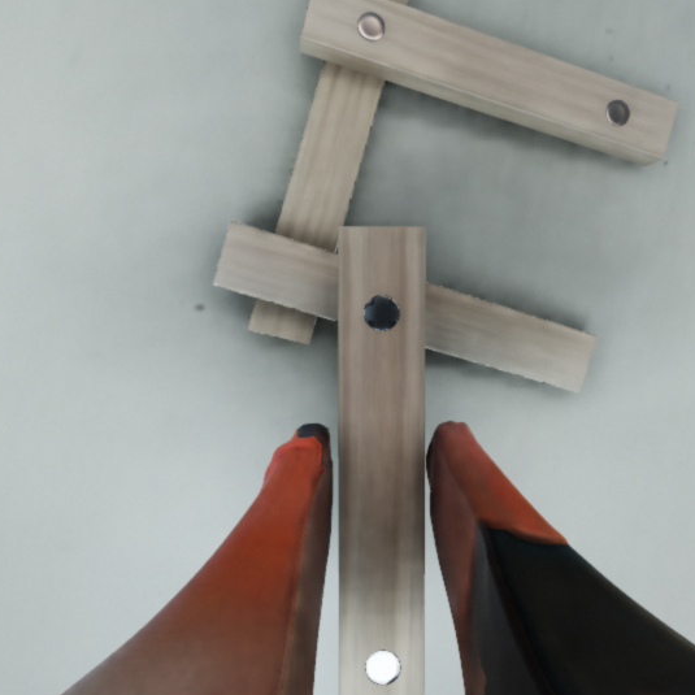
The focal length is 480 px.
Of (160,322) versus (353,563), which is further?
(160,322)

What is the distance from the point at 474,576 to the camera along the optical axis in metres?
0.076

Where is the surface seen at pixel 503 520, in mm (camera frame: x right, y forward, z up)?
(23, 70, -25)

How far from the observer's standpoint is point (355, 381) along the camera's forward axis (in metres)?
0.099

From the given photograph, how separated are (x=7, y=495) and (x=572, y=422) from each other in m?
0.170

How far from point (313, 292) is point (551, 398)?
0.262ft

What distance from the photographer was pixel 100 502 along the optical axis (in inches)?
5.64

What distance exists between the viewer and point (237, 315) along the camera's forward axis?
0.467ft

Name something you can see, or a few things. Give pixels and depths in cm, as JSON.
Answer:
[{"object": "plain wooden stick", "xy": [499, 346], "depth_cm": 13.5}]

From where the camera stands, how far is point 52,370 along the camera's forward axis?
142mm

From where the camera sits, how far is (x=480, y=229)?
0.470ft

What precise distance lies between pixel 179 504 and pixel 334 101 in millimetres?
125

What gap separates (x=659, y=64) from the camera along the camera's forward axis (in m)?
0.143

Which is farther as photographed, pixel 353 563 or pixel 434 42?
pixel 434 42

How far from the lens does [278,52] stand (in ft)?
0.460

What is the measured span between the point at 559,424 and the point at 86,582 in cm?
15.0

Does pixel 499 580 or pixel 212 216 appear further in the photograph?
pixel 212 216

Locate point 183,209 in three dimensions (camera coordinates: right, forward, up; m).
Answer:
(-0.048, 0.141, 0.041)
